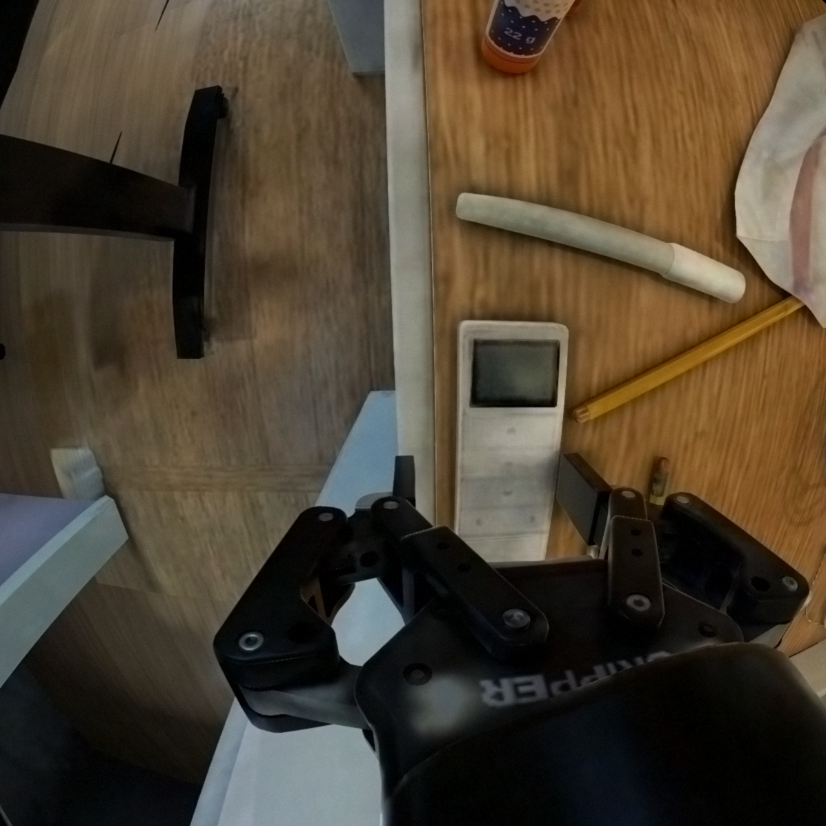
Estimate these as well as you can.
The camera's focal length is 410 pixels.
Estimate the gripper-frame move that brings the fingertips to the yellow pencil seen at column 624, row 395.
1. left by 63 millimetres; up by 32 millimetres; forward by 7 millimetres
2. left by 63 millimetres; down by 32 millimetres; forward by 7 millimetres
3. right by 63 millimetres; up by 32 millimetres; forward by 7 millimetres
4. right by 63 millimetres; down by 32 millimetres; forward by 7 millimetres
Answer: 3
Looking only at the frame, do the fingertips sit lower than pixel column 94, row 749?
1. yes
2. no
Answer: 2
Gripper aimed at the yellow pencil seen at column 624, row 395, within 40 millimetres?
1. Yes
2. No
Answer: 2
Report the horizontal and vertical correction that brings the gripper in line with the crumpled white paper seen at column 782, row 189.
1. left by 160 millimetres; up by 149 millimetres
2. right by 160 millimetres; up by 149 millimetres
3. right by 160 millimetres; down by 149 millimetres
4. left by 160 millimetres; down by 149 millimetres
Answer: 2
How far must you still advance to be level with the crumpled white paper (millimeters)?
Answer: 6 millimetres
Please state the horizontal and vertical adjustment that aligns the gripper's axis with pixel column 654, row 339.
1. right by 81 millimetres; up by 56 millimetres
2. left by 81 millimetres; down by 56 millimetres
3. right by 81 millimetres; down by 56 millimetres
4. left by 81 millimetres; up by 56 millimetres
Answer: 1
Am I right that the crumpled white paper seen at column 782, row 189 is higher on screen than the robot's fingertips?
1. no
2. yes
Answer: 2
